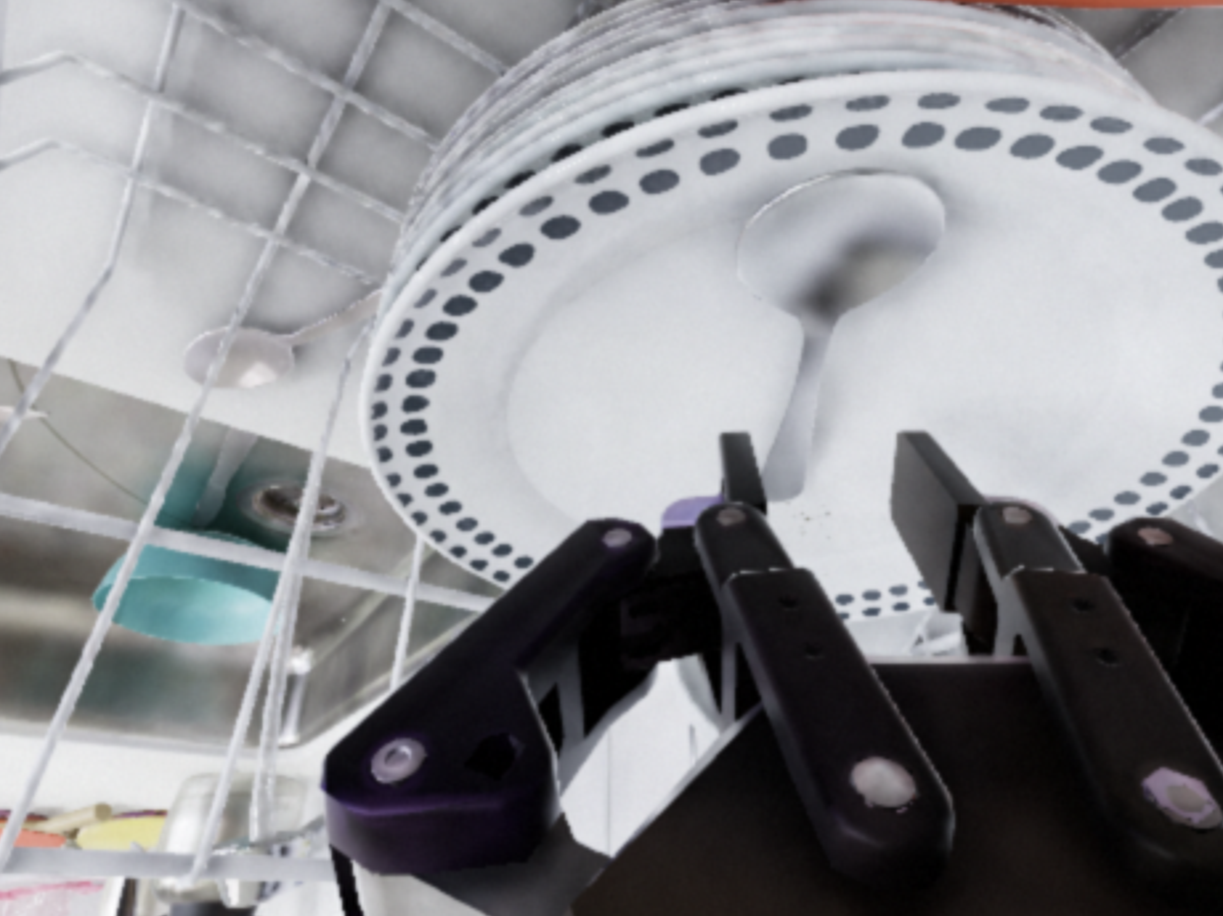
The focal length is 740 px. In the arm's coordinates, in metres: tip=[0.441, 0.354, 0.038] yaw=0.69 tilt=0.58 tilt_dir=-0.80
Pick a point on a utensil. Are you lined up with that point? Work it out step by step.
Utensil: pixel (839, 242)
Where the gripper would land: (789, 309)
Offset right in the image ~ 0.009 m
Offset up in the image ~ 0.026 m
Image right, in the arm's axes = (cos(yaw), sin(yaw)) = (cos(0.69), sin(0.69)) = (0.771, 0.637)
Image up, in the arm's axes = (-sin(yaw), cos(yaw)) = (-0.637, 0.771)
Move = offset right * image right + offset up * image up = 0.009 * (0.771, 0.637) + 0.026 * (-0.637, 0.771) = (-0.010, 0.026) m
New position = tip + move = (0.441, 0.354) + (-0.010, 0.026) = (0.431, 0.380) m
Length of the move = sqrt((-0.010)**2 + 0.026**2) = 0.028 m
Lined up (within 0.02 m)? 0.028 >= 0.02, so no
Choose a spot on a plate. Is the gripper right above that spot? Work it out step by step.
Plate: pixel (783, 49)
Where the gripper would land: (789, 309)
Offset right in the image ~ -0.007 m
Offset up in the image ~ 0.069 m
Image right, in the arm's axes = (cos(yaw), sin(yaw)) = (cos(0.69), sin(0.69)) = (0.771, 0.637)
Image up, in the arm's axes = (-sin(yaw), cos(yaw)) = (-0.637, 0.771)
Move = offset right * image right + offset up * image up = -0.007 * (0.771, 0.637) + 0.069 * (-0.637, 0.771) = (-0.049, 0.049) m
New position = tip + move = (0.441, 0.354) + (-0.049, 0.049) = (0.392, 0.403) m
Length of the move = sqrt((-0.049)**2 + 0.049**2) = 0.069 m
Lined up (within 0.02 m)? 0.069 >= 0.02, so no
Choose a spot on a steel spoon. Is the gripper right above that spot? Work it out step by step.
Steel spoon: pixel (253, 357)
Where the gripper would land: (789, 309)
Offset right in the image ~ -0.211 m
Offset up in the image ~ -0.093 m
Image right, in the arm's axes = (cos(yaw), sin(yaw)) = (cos(0.69), sin(0.69)) = (0.771, 0.637)
Image up, in the arm's axes = (-sin(yaw), cos(yaw)) = (-0.637, 0.771)
Move = offset right * image right + offset up * image up = -0.211 * (0.771, 0.637) + (-0.093) * (-0.637, 0.771) = (-0.103, -0.206) m
New position = tip + move = (0.441, 0.354) + (-0.103, -0.206) = (0.338, 0.148) m
Length of the move = sqrt((-0.103)**2 + (-0.206)**2) = 0.230 m
Lined up (within 0.02 m)? 0.230 >= 0.02, so no
